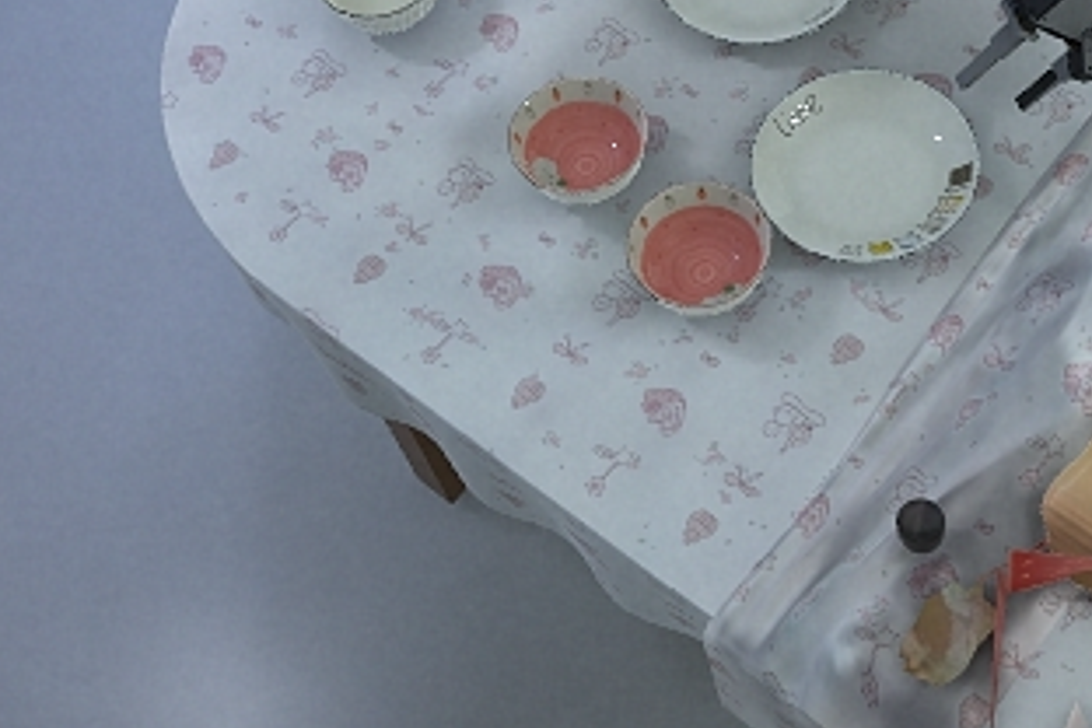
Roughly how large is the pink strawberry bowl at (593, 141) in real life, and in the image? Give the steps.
Physical size ≈ 12.4 cm
Edges: (507, 140), (646, 140)
Apparent size = 646 − 507 = 139 px
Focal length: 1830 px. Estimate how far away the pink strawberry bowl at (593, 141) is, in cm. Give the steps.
Distance = focal length × physical size ÷ apparent size = 1830 × 12.4 ÷ 139 = 163.3 cm
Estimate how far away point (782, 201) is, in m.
1.62
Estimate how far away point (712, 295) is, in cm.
158.4
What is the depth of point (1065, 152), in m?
1.65
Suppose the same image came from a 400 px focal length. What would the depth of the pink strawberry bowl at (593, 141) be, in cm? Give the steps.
Distance = focal length × physical size ÷ apparent size = 400 × 12.4 ÷ 139 = 35.7 cm
